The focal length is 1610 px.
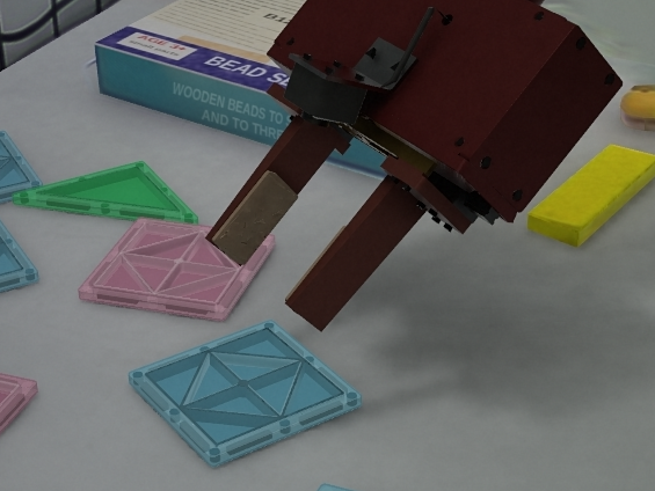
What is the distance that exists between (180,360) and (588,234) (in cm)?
22.4

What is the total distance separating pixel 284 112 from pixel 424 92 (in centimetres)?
25.0

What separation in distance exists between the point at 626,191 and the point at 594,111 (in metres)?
0.199

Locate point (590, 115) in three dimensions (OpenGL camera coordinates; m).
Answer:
(0.105, 0.052, -0.642)

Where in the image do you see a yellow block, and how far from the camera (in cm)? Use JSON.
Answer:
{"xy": [584, 210], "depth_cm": 81.3}

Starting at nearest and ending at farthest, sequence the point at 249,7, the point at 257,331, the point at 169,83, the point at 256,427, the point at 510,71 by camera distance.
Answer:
the point at 510,71, the point at 256,427, the point at 257,331, the point at 169,83, the point at 249,7

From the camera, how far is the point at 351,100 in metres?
0.647

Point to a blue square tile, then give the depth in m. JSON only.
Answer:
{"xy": [292, 394], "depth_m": 0.687}

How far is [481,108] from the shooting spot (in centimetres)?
62.3

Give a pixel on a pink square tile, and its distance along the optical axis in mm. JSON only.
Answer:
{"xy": [184, 270], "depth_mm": 779}

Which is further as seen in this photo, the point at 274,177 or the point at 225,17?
the point at 225,17

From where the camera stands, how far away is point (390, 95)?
65.6 centimetres

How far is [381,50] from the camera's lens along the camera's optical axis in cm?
66.9

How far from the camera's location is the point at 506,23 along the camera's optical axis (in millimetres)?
638

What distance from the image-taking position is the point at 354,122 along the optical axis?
2.142ft

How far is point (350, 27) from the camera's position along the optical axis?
0.691 meters

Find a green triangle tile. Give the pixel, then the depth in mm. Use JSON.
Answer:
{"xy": [82, 195], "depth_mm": 849}

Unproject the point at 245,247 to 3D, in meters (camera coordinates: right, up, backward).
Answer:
(-0.036, -0.001, -0.701)

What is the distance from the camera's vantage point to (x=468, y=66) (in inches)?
25.14

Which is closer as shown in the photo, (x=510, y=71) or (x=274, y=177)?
(x=510, y=71)

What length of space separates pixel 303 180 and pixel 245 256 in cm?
4.2
